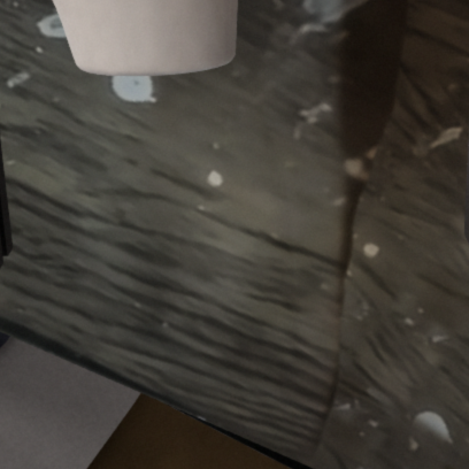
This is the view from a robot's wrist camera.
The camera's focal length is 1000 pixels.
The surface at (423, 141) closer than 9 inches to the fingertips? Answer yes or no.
yes
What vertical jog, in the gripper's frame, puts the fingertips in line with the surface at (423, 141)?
down by 0.042 meters
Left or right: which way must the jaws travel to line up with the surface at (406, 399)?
right
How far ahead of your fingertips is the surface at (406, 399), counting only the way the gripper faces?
0.134 meters
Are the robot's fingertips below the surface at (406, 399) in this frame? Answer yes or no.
no
